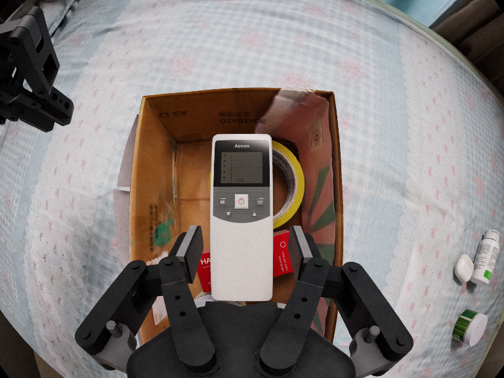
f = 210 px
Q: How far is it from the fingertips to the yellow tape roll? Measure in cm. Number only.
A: 8.3
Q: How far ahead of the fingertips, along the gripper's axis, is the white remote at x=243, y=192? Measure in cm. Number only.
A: 4.3
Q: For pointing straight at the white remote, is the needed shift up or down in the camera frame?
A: up
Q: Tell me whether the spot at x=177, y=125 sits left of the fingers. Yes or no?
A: Yes
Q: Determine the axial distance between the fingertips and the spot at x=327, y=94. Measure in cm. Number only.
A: 5.1
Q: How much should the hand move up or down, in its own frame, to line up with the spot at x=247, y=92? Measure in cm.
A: up: 10.0
